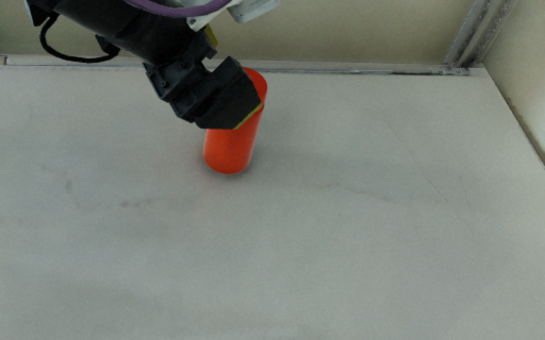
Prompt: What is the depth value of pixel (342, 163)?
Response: 70.8 cm

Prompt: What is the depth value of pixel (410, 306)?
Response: 60.1 cm

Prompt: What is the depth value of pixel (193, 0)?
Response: 49.3 cm

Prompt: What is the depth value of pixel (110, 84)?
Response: 71.6 cm

